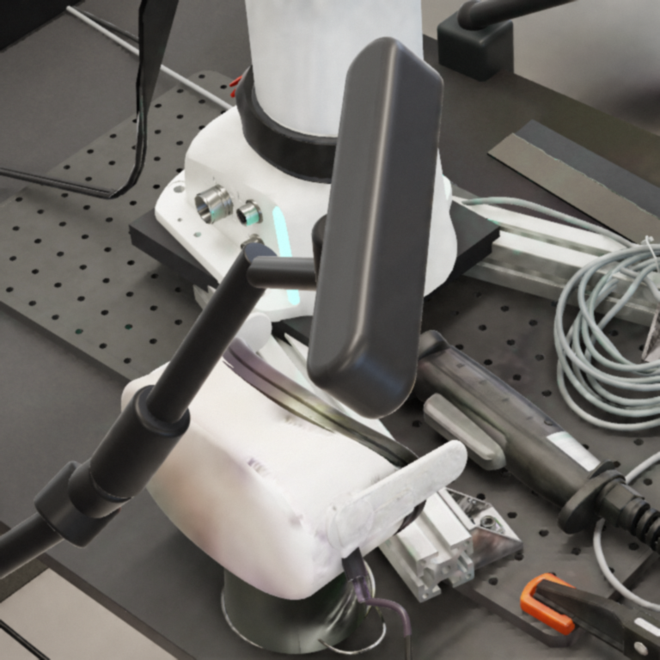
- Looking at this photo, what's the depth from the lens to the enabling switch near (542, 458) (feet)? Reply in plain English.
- From the lens, the enabling switch near (542, 458) is about 4.2 ft away.
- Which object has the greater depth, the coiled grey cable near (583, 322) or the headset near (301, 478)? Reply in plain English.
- From the camera's viewpoint, the farther of the coiled grey cable near (583, 322) and the headset near (301, 478) is the coiled grey cable.
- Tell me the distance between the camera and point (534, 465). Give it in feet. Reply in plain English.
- The depth of point (534, 465) is 4.2 ft.
